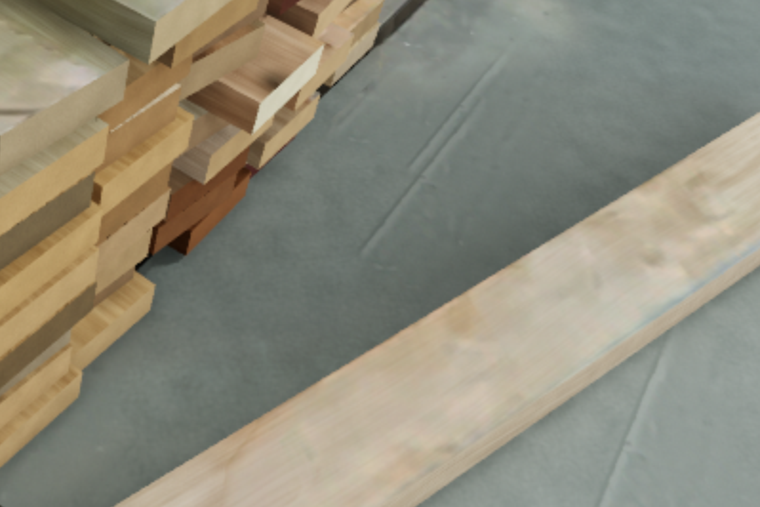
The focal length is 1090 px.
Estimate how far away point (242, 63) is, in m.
0.635
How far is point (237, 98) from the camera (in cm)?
62.1
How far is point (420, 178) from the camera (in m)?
0.824
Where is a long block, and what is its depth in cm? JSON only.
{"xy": [164, 105], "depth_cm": 56.8}
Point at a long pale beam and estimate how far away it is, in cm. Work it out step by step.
Position in the image: (313, 448)
Endpoints: (382, 342), (462, 473)
Apparent size = sqrt((462 - 382)^2 + (473 - 342)^2) = 153 px
True size ≈ 8.8 cm
Distance from the camera = focal length * true size / apparent size = 1090 * 8.8 / 153 = 62.7 cm
